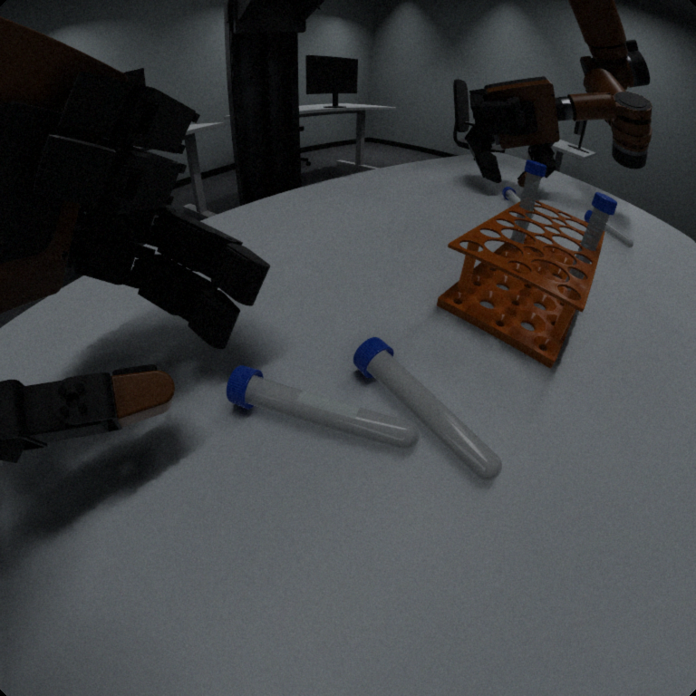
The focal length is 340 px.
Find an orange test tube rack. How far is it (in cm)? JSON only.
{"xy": [547, 325], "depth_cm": 22.4}
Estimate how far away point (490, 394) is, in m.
0.187
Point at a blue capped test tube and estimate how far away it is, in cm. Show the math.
Position in the image: (344, 423)
Edge pixels: (246, 389), (418, 439)
Apparent span = √((418 - 246)² + (439 - 389)²) = 179 px
Real span ≈ 8.9 cm
Distance = focal length · real span / apparent span = 340 · 8.9 / 179 = 16.9 cm
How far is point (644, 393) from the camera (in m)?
0.183
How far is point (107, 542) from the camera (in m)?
0.114
